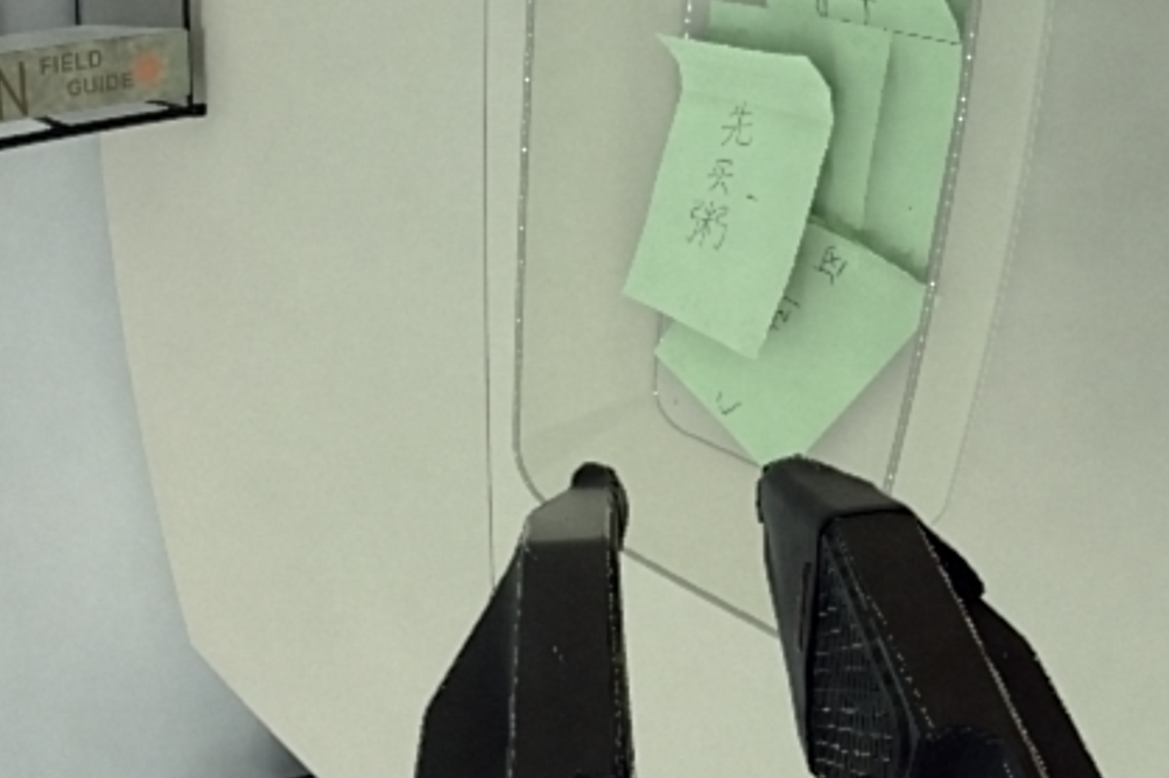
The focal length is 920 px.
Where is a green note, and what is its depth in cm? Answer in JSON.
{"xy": [694, 233], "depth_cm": 22.7}
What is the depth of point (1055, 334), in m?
0.19
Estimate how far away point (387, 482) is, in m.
0.40
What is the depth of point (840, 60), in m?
0.20
